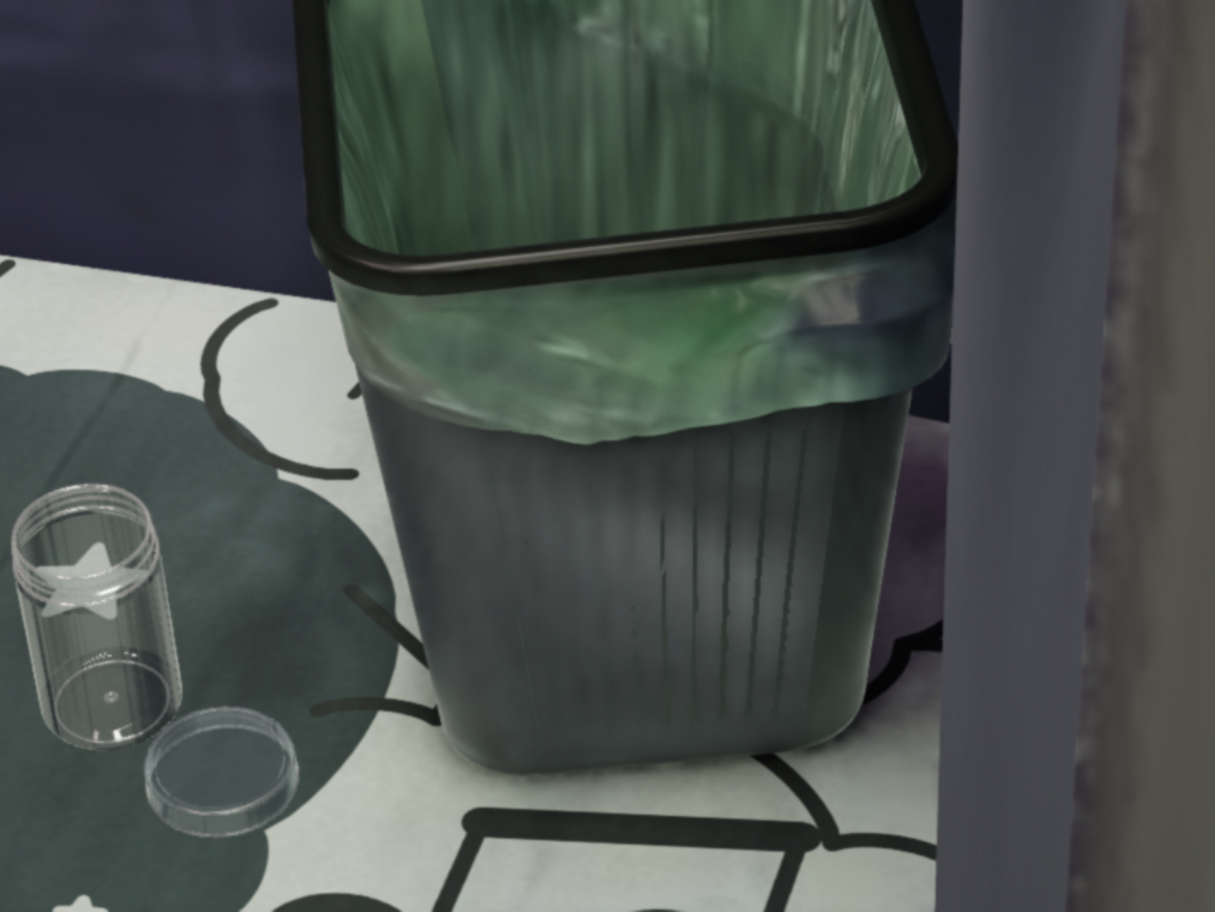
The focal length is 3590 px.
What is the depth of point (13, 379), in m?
1.659
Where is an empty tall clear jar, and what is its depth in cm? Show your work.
Position in the image: (110, 572)
Endpoints: (72, 485), (123, 747)
Span in pixels = √((123 - 72)² + (747 - 485)²) = 267 px
Actual span ≈ 11.0 cm
Depth = focal length × actual span / span in pixels = 3590 × 11.0 / 267 = 147.9 cm
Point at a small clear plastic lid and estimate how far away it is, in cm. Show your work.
Position in the image: (210, 795)
Endpoints: (145, 780), (297, 763)
Span in pixels = √((297 - 145)² + (780 - 763)²) = 153 px
Actual span ≈ 6.1 cm
Depth = focal length × actual span / span in pixels = 3590 × 6.1 / 153 = 143.1 cm
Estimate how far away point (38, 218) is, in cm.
172.0
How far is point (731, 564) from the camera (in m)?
1.352
